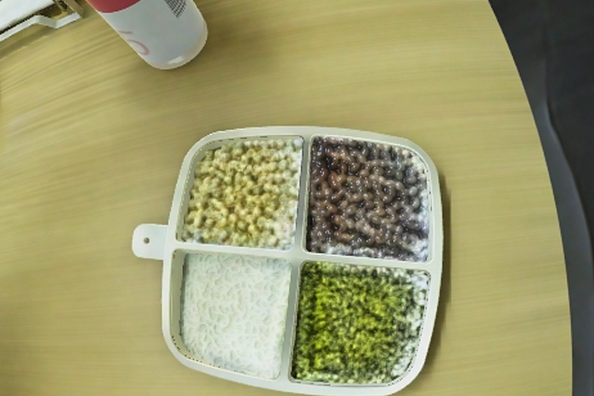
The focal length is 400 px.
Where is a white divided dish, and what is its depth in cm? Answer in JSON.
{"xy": [158, 244], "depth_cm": 26.2}
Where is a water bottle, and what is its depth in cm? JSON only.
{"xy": [153, 18], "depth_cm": 23.4}
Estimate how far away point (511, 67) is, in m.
0.23
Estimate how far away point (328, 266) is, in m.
0.24
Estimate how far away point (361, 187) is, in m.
0.24
